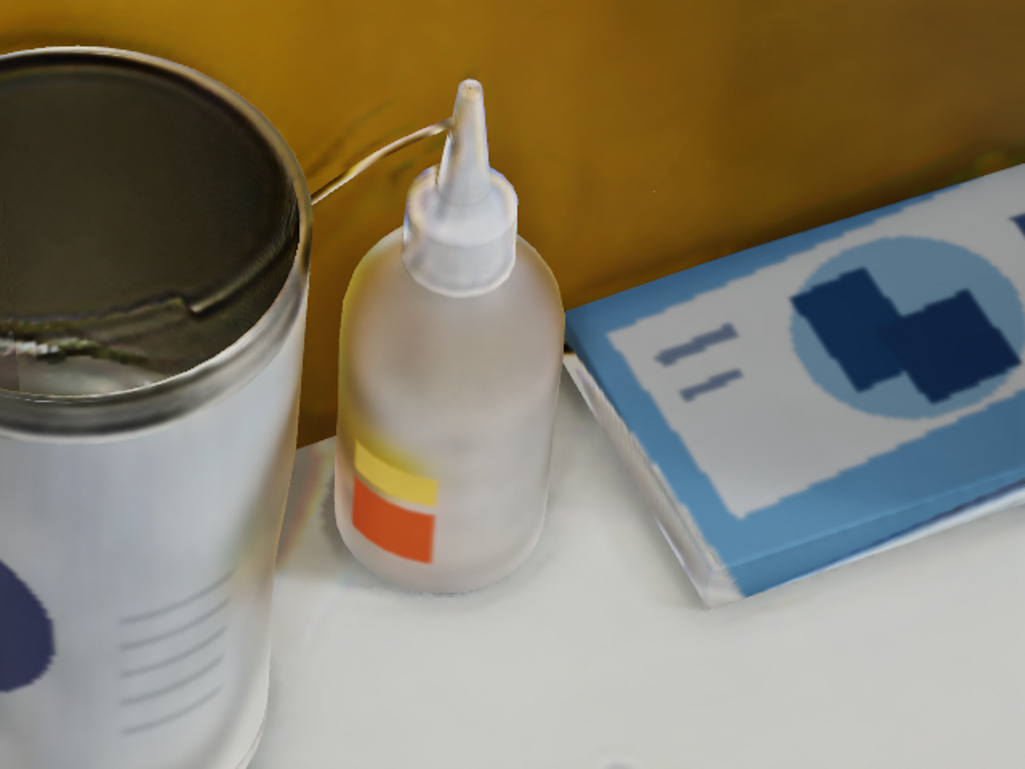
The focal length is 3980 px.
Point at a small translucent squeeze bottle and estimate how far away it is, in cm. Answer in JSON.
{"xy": [471, 447], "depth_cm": 87.3}
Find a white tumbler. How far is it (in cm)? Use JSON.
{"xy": [52, 367], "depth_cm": 86.1}
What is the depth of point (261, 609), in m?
0.84
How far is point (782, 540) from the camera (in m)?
0.91
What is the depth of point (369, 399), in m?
0.87
